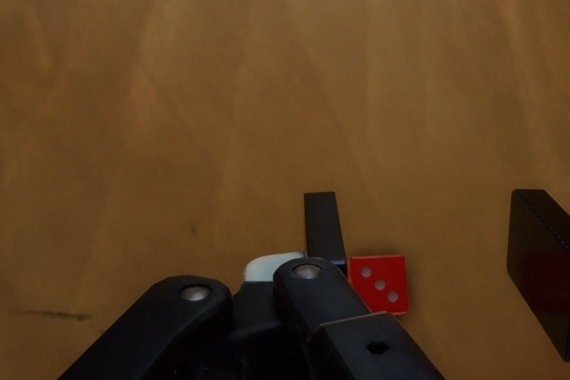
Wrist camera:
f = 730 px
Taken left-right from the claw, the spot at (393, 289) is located 2 mm left.
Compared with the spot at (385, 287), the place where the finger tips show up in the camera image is higher.
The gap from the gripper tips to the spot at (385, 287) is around 36 mm.
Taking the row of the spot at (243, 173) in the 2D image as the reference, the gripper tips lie below it.
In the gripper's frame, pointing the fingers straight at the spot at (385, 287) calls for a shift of 4 mm left and 28 mm down.
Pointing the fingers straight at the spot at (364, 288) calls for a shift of 10 mm left and 28 mm down.
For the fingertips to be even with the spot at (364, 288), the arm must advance 23 mm.
